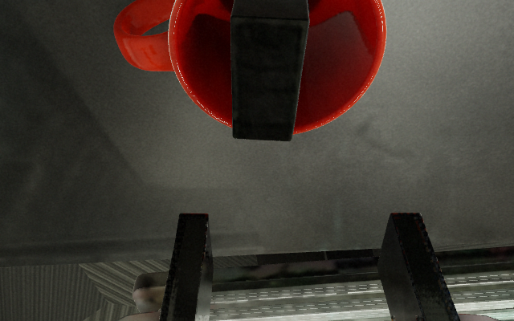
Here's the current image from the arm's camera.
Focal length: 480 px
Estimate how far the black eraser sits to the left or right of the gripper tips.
0.009 m to the left
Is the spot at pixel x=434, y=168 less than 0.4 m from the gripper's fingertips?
yes
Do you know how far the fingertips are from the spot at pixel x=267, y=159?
0.257 m
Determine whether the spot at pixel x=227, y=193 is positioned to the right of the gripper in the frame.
no
